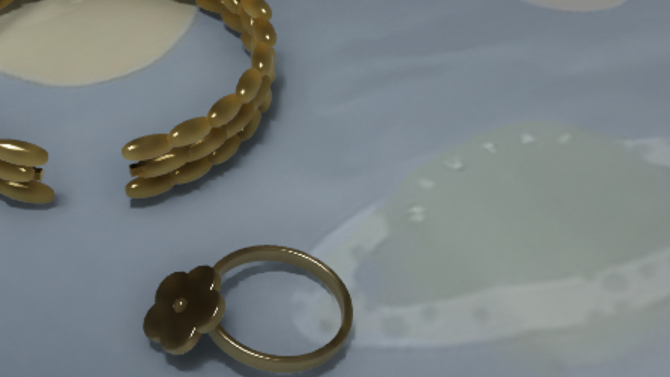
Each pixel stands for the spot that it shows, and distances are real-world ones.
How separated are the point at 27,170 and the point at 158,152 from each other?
0.70 inches

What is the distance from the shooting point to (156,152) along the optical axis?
148 mm

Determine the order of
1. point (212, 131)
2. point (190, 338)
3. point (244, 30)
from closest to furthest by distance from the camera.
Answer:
point (190, 338) < point (212, 131) < point (244, 30)

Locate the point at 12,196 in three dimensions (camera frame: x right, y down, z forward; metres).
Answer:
(-0.044, 0.001, 0.150)

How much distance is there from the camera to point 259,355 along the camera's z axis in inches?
5.18

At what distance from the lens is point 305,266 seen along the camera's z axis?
14.5 centimetres

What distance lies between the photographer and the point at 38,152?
14.6cm

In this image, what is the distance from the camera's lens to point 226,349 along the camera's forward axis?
133 millimetres

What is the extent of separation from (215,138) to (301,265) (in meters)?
0.023

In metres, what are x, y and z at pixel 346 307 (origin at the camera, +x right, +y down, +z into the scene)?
(0.001, 0.015, 0.140)

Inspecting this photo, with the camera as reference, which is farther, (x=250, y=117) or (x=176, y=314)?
(x=250, y=117)

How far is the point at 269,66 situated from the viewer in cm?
16.1

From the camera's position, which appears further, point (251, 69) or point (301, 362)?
point (251, 69)

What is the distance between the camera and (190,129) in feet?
0.491

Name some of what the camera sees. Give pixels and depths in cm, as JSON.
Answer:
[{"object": "gold braided cuff bangle", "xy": [164, 150], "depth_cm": 14.9}, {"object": "gold ring", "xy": [193, 295], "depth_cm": 13.5}]

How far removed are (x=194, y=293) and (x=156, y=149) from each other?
23 mm

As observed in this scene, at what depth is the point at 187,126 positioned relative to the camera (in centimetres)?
14.9
